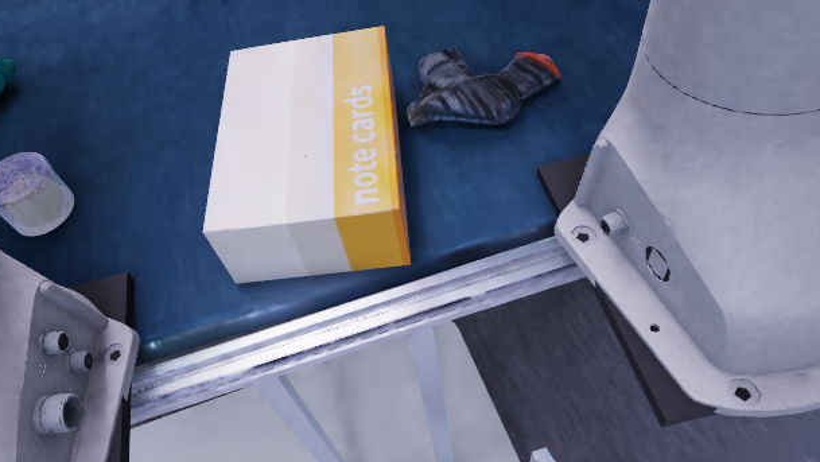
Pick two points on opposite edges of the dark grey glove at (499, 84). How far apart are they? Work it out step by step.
True size ~ 10.7 cm
Opposite edges: (424, 86), (550, 84)
Size in pixels = sqrt((550 - 424)**2 + (86 - 84)**2) = 126 px
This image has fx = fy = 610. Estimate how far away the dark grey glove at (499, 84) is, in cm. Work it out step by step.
Distance = focal length * true size / size in pixels = 610 * 10.7 / 126 = 51.8 cm
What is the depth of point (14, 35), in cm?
74.0
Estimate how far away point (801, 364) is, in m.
0.343
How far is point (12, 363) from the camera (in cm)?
35.8
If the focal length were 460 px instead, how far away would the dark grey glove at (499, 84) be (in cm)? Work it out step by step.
Distance = focal length * true size / size in pixels = 460 * 10.7 / 126 = 39.1 cm
